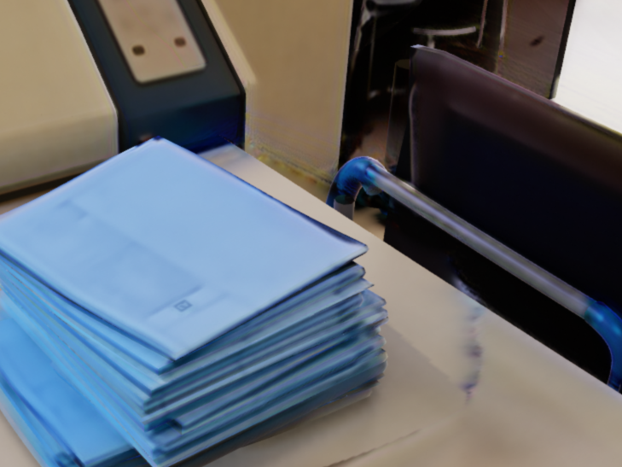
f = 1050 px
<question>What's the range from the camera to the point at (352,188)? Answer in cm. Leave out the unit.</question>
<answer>128.3</answer>
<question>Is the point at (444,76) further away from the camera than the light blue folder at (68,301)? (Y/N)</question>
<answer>Y.</answer>
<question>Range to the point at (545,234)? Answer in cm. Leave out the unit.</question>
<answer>107.4</answer>
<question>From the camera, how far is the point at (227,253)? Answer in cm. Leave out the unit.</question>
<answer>88.3</answer>
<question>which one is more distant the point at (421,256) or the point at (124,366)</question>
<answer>point at (421,256)</answer>
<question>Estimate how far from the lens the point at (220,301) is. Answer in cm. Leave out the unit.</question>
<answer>81.7</answer>
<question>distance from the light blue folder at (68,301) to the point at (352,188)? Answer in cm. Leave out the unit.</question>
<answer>50.5</answer>
